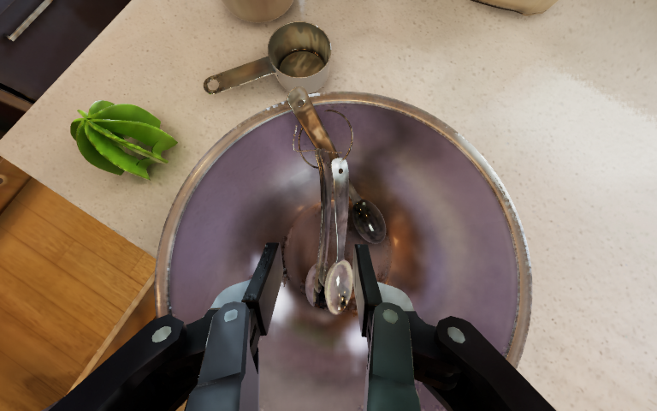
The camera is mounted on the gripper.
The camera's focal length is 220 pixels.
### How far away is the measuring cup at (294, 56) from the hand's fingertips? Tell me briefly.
Distance is 20.5 centimeters.

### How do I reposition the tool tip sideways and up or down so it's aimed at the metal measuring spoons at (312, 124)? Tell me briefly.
You'd go 0.4 centimeters left and 6.1 centimeters up.

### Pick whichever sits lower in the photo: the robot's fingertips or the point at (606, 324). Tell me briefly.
In the photo, the point at (606, 324) appears lower than the robot's fingertips.

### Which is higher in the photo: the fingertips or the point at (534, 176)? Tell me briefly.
In the photo, the point at (534, 176) appears higher than the fingertips.

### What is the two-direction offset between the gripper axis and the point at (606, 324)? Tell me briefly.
You'd go 24.7 centimeters right and 10.0 centimeters down.

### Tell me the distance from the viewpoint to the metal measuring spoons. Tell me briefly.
About 13.2 centimeters from the camera.

